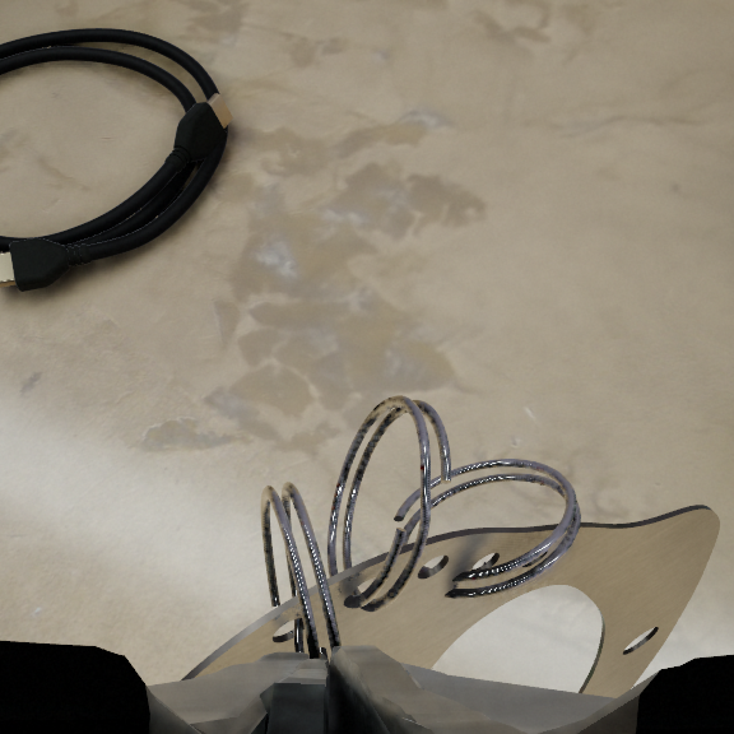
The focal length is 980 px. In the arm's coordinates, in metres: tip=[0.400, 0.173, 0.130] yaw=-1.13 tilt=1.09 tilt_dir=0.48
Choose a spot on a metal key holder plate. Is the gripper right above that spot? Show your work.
Metal key holder plate: pixel (618, 579)
Where the gripper would land: below the image
Offset right in the image ≈ 0.040 m
Offset up in the image ≈ 0.024 m
Image right, in the arm's axes = (cos(yaw), sin(yaw)) = (cos(-1.13), sin(-1.13)) = (0.427, -0.904)
Image up, in the arm's axes = (-sin(yaw), cos(yaw)) = (0.904, 0.427)
Move = offset right · image right + offset up · image up = 0.040 · (0.427, -0.904) + 0.024 · (0.904, 0.427) = (0.039, -0.026) m
Target = tip + move = (0.400, 0.173) + (0.039, -0.026) = (0.439, 0.147) m
Length of the move = √(0.039² + (-0.026)²) = 0.047 m
Lined up (within 0.02 m)? 0.047 ≥ 0.02, so no
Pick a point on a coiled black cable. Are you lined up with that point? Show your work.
Coiled black cable: pixel (195, 136)
Where the gripper would land: below the image
Offset right in the image ≈ -0.068 m
Offset up in the image ≈ 0.287 m
Image right, in the arm's axes = (cos(yaw), sin(yaw)) = (cos(-1.13), sin(-1.13)) = (0.427, -0.904)
Image up, in the arm's axes = (-sin(yaw), cos(yaw)) = (0.904, 0.427)
Move = offset right · image right + offset up · image up = -0.068 · (0.427, -0.904) + 0.287 · (0.904, 0.427) = (0.230, 0.184) m
Target = tip + move = (0.400, 0.173) + (0.230, 0.184) = (0.630, 0.357) m
Length of the move = √(0.230² + 0.184²) = 0.295 m
Lined up (within 0.02 m)? 0.295 ≥ 0.02, so no
